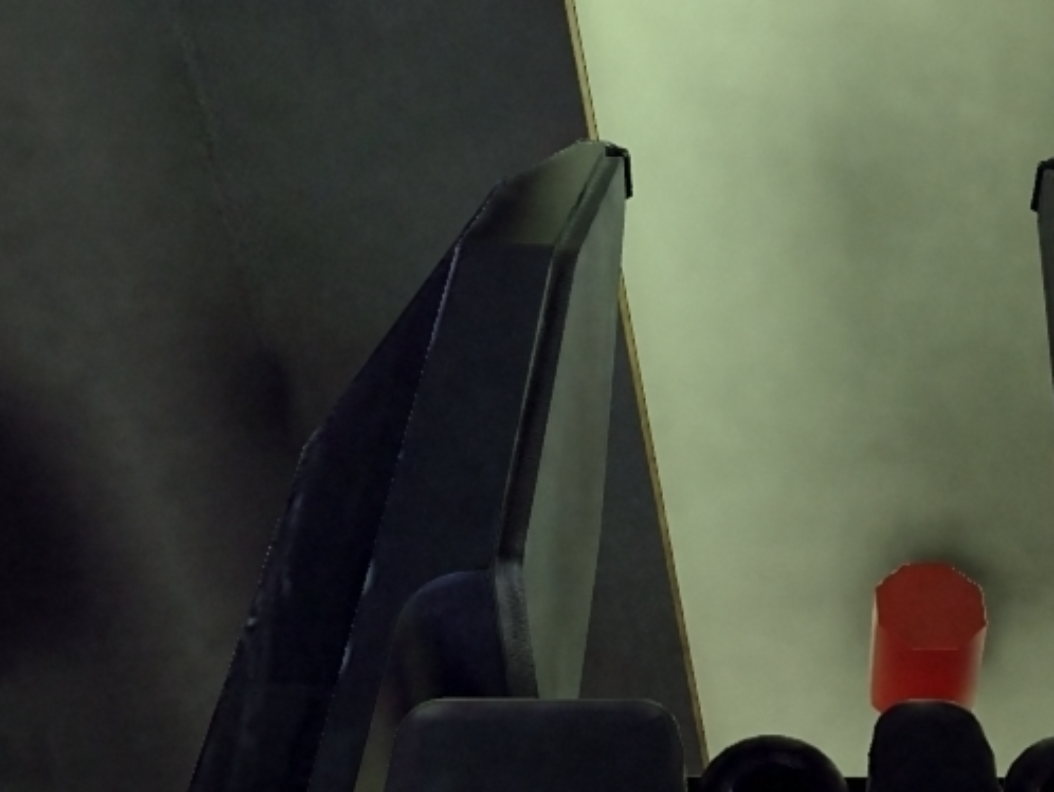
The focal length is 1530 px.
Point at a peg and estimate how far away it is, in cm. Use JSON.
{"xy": [938, 598], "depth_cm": 21.4}
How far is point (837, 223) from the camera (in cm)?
20.0
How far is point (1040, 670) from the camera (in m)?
0.233
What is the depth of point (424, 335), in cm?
9.7
